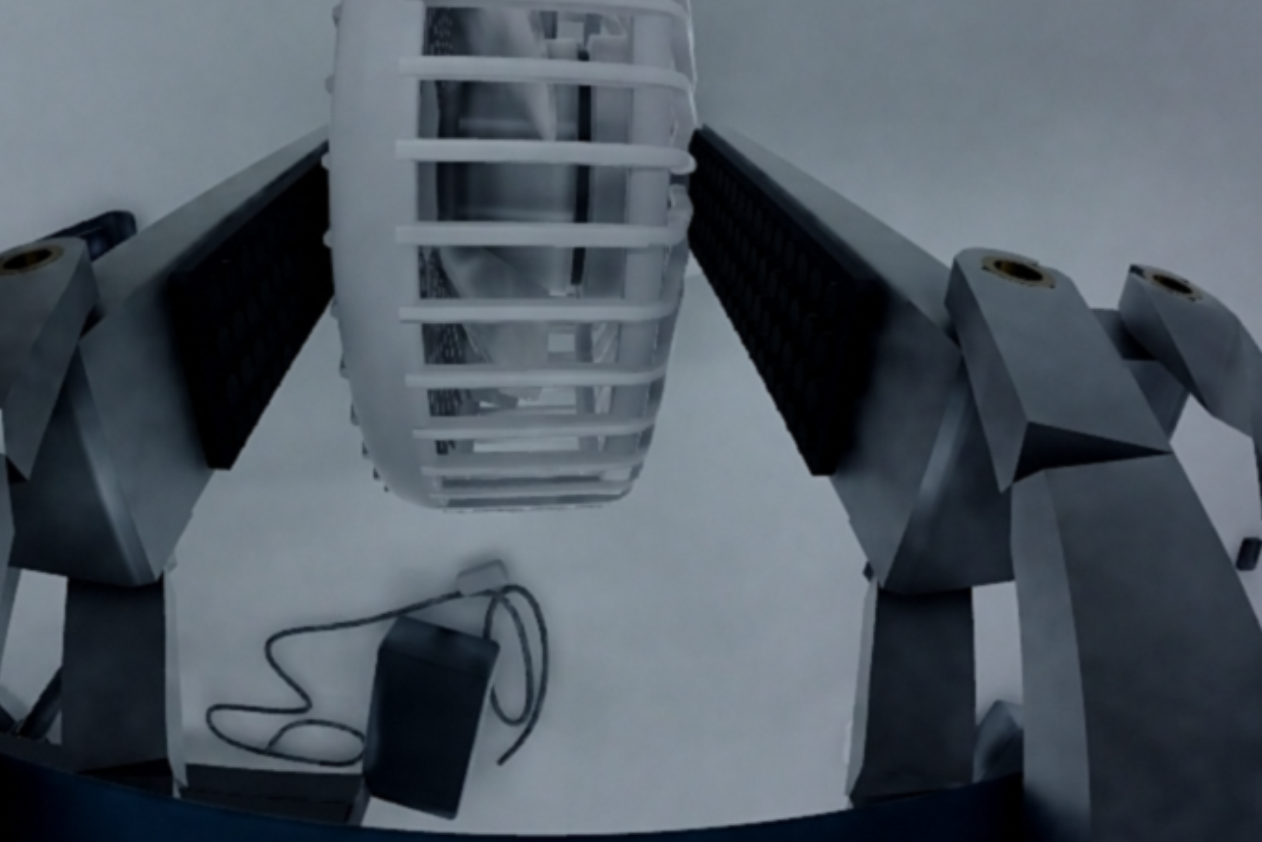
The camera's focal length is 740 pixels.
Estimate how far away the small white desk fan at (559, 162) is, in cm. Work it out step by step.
Real size ≈ 4.1 cm
Edges: (329, 169), (694, 159)
Apparent size = sqrt((694 - 329)^2 + (169 - 159)^2) = 365 px
Distance from the camera = focal length * real size / apparent size = 740 * 4.1 / 365 = 8.3 cm
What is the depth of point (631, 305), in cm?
8.6
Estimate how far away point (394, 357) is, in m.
0.088
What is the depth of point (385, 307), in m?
0.084
